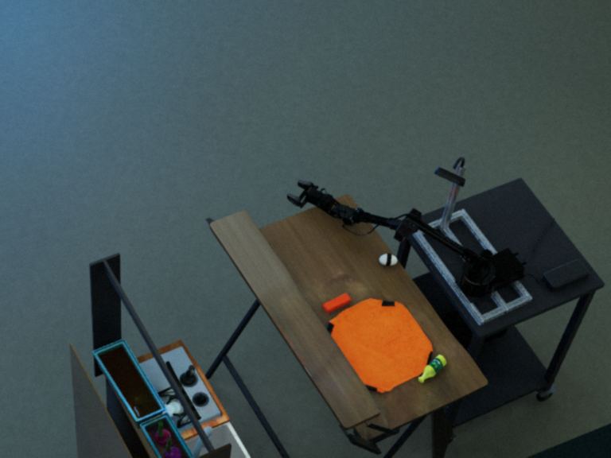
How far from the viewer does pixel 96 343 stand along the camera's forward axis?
381.5 centimetres

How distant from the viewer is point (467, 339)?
14.959 ft

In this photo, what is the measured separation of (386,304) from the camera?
4.014 meters

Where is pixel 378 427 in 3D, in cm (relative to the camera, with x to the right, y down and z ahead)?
(20.1, 54.8, 367.9)

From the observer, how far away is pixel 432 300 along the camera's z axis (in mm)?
4345

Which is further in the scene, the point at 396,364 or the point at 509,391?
the point at 509,391

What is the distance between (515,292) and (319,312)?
61.3cm

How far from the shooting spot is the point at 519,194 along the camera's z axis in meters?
4.323

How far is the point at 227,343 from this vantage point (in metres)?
4.525

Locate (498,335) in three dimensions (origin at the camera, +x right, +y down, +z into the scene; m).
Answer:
(0.675, 0.372, 4.662)

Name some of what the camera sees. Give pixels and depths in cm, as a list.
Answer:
- yellow green bottle (433,365): 386.6 cm
- red block (337,301): 399.3 cm
- power supply brick (580,273): 410.3 cm

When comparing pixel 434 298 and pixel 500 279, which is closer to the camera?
pixel 500 279

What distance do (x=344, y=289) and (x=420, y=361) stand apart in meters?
0.327

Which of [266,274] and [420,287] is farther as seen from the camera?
[420,287]

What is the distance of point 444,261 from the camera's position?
4126 mm

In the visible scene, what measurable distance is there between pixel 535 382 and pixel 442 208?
2.506 feet

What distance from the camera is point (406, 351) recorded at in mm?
3925

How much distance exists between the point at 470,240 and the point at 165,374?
4.104 ft
